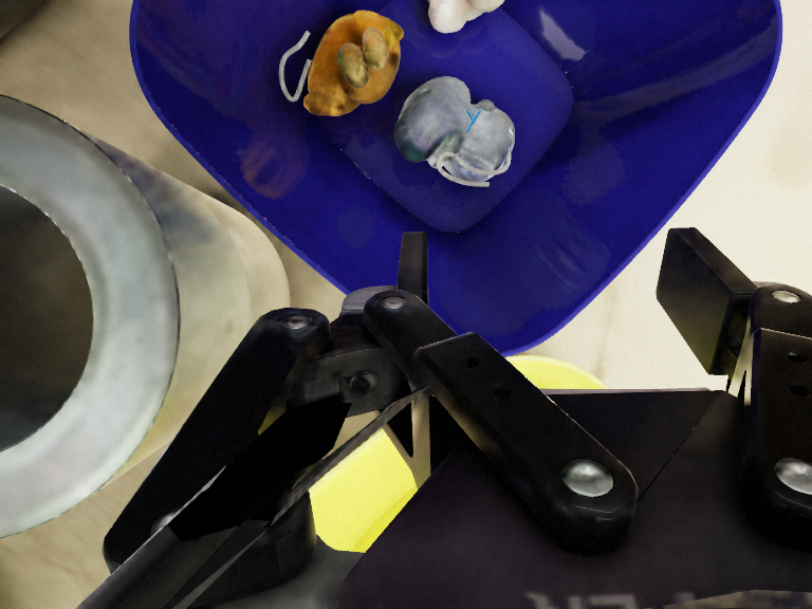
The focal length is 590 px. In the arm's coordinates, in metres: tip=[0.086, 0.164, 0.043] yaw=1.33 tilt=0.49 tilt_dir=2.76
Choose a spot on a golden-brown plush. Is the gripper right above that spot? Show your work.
Golden-brown plush: pixel (342, 65)
Where the gripper would land: (482, 267)
Error right in the picture ~ -0.060 m
Error up in the picture ~ 0.079 m
Picture right, in the arm's axes = (cos(yaw), sin(yaw)) = (cos(1.33), sin(1.33)) = (0.238, 0.971)
Picture up, in the arm's axes = (-sin(yaw), cos(yaw)) = (-0.971, 0.238)
Move = error right * picture right + error up * picture up = -0.060 * (0.238, 0.971) + 0.079 * (-0.971, 0.238) = (-0.091, -0.039) m
Goal = tip + move = (0.086, 0.164) + (-0.091, -0.039) = (-0.005, 0.125) m
Distance to move = sqrt((-0.091)**2 + (-0.039)**2) = 0.099 m
Lined up (within 0.02 m)? 0.099 >= 0.02, so no
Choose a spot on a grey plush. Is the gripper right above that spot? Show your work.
Grey plush: pixel (442, 103)
Where the gripper would land: (482, 267)
Error right in the picture ~ -0.019 m
Error up in the picture ~ 0.069 m
Picture right, in the arm's axes = (cos(yaw), sin(yaw)) = (cos(1.33), sin(1.33)) = (0.238, 0.971)
Picture up, in the arm's axes = (-sin(yaw), cos(yaw)) = (-0.971, 0.238)
Move = error right * picture right + error up * picture up = -0.019 * (0.238, 0.971) + 0.069 * (-0.971, 0.238) = (-0.072, -0.002) m
Goal = tip + move = (0.086, 0.164) + (-0.072, -0.002) = (0.014, 0.162) m
Distance to move = sqrt((-0.072)**2 + (-0.002)**2) = 0.072 m
Lined up (within 0.02 m)? 0.072 >= 0.02, so no
